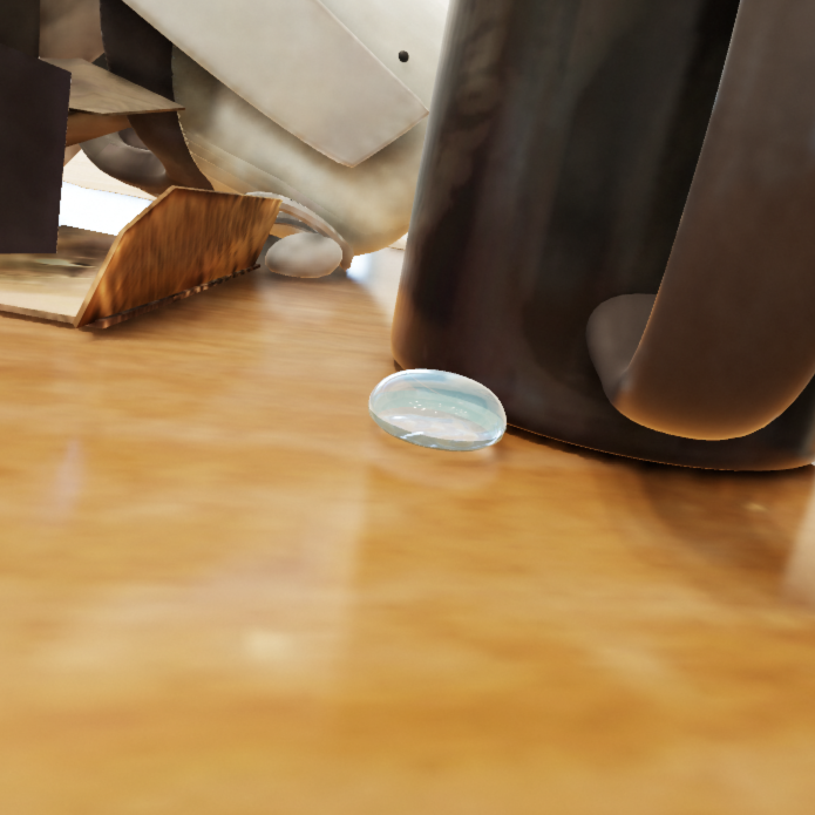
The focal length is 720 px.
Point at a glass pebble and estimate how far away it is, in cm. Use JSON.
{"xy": [441, 408], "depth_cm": 9.4}
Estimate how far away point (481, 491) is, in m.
0.088
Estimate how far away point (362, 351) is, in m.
0.145
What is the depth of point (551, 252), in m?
0.101
